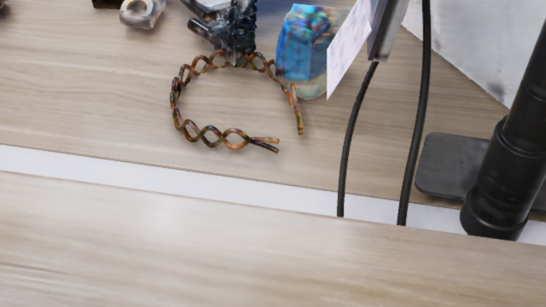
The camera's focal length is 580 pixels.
Input: Which is farther out, the twisted headband at <221, 137> or the spot at <424, 280>?
Output: twisted headband at <221, 137>
Input: Which is farther out, the spot at <492, 78> or the spot at <537, 68>?
Output: spot at <492, 78>
Input: Which is farther out, the spot at <314, 200> or the spot at <157, 35>?
Output: spot at <157, 35>
Input: Which is farther out, the spot at <93, 118> or the spot at <70, 213>?
Output: spot at <93, 118>
Input: Using depth, how far is the twisted headband at <221, 137> from the spot at <314, 200> (cm)? Leave out the unit.
Output: 10.6
